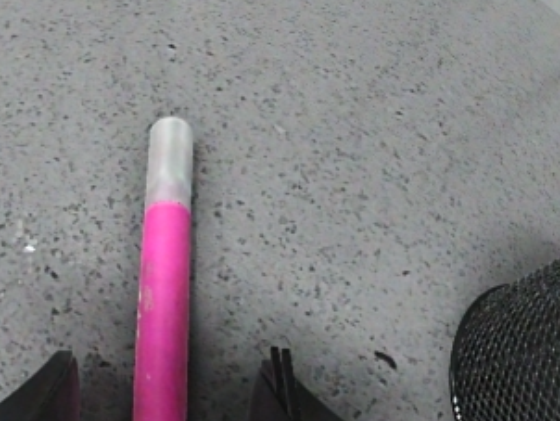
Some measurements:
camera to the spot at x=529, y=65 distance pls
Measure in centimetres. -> 27.1
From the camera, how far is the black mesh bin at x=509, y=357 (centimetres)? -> 12.9
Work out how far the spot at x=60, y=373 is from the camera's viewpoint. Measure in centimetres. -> 9.3
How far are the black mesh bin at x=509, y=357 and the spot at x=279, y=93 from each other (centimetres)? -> 13.4
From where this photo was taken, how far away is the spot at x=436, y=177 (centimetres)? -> 19.6
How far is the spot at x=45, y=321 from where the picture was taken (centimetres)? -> 12.7
